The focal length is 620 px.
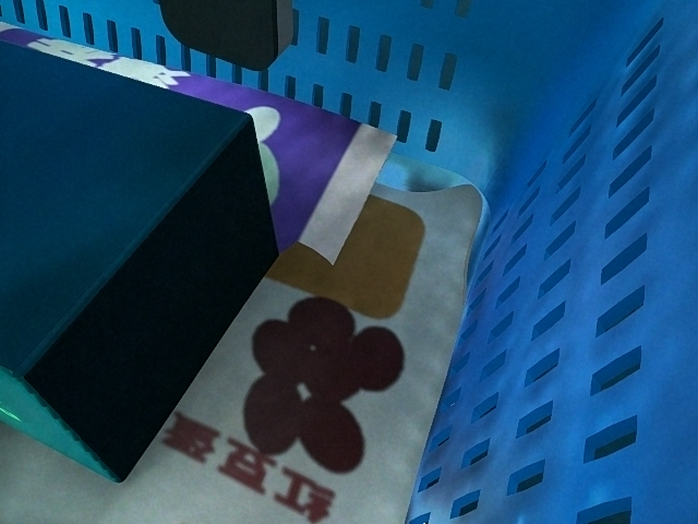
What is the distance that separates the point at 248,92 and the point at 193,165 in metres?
0.065

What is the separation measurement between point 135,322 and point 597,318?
6.1 centimetres

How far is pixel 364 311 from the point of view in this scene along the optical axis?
12.2 cm

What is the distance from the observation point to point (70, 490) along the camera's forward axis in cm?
10.1

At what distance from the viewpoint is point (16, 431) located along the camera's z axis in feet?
0.347

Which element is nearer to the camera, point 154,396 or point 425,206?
point 154,396

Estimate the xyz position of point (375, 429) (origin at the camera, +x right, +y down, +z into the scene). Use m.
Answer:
(0.005, 0.030, 0.109)

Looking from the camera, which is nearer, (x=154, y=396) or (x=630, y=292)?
(x=630, y=292)

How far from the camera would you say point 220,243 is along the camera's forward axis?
0.340 ft

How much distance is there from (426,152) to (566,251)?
0.072 meters

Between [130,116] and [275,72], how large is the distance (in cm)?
6.1

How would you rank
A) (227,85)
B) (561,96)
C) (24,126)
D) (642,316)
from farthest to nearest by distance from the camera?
(227,85), (561,96), (24,126), (642,316)

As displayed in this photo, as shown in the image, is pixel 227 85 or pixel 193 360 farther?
pixel 227 85

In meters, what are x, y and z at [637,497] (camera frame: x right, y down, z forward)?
(0.022, 0.018, 0.048)

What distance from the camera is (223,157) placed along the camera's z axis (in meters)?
0.095

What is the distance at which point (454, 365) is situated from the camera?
116 millimetres

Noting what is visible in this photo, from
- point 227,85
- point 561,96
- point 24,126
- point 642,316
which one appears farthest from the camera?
point 227,85

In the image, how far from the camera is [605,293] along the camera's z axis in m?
0.068

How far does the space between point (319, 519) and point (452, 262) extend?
6.0 cm

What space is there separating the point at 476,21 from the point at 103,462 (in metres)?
0.108

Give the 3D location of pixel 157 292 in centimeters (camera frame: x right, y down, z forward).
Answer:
(-2.8, 0.4, 9.1)

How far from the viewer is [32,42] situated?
149mm

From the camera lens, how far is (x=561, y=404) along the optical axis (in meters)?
0.068
